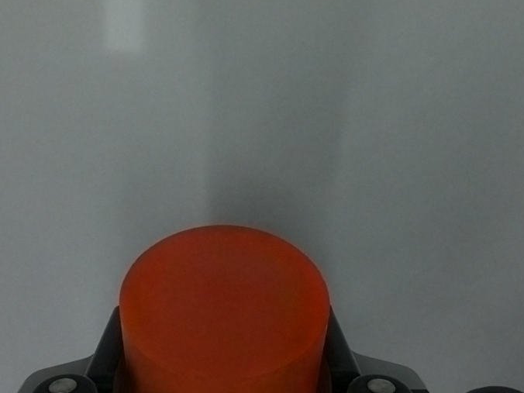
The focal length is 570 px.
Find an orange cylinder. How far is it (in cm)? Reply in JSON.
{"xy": [227, 389], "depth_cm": 10.6}
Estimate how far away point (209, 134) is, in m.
0.205
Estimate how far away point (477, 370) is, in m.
0.233
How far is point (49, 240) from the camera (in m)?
0.218
